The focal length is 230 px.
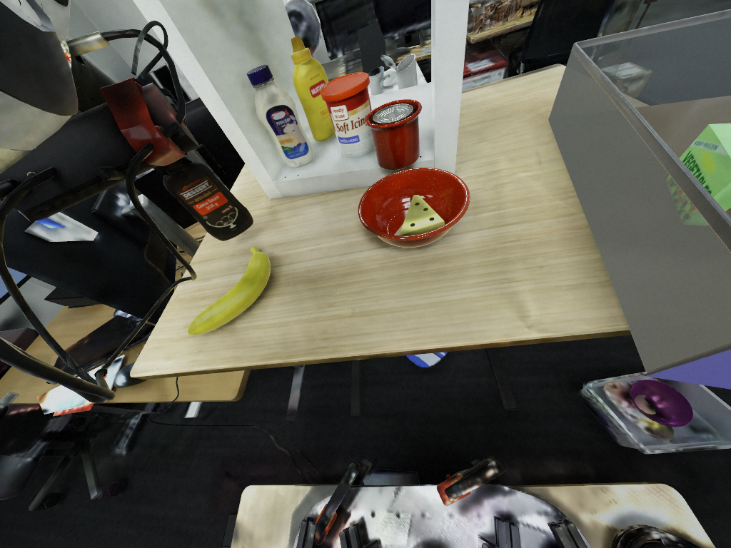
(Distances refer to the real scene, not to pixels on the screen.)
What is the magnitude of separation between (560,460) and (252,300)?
4.235ft

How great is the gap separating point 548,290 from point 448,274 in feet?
0.364

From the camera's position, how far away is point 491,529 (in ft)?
1.044

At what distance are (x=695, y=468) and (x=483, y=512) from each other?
116.0 cm

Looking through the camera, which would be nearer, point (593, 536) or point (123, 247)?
point (593, 536)

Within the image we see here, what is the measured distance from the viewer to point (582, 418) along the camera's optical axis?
0.944m

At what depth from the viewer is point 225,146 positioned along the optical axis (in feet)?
2.728

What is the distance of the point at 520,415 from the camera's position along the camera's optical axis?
99.5 centimetres

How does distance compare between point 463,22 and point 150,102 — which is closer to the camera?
point 150,102

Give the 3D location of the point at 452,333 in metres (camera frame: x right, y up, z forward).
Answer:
(0.101, -0.069, 0.260)

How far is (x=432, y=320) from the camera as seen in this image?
27.5 centimetres

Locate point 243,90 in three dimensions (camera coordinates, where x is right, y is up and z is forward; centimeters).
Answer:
(-22.5, 33.6, 41.5)

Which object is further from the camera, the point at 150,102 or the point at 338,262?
the point at 338,262

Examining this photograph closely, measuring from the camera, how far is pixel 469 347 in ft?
0.835

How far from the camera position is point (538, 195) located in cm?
34.9

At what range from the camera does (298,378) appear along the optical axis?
4.282 ft

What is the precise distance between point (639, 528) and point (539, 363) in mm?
953

